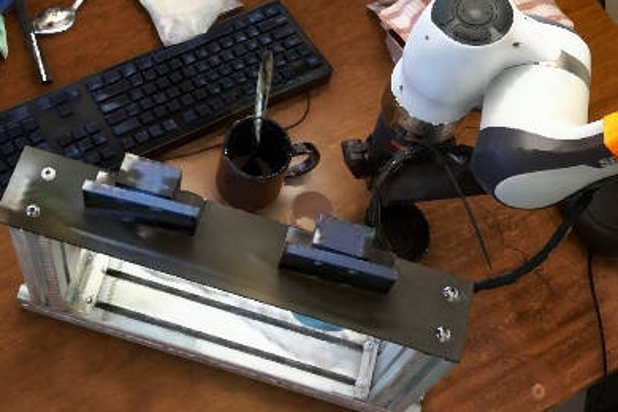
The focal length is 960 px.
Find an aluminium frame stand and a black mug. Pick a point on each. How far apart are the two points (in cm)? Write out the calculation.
Aluminium frame stand: at (61, 233), depth ≈ 86.5 cm
Black mug: at (235, 186), depth ≈ 112.7 cm
Offset across the image ≈ 16.0 cm
Depth offset = 112.7 - 86.5 = 26.2 cm
Distance = √(offset across the image² + depth offset²) = √(16.0² + 26.2²) = 30.7 cm
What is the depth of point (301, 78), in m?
1.233
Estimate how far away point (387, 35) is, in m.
1.291
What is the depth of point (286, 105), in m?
1.250
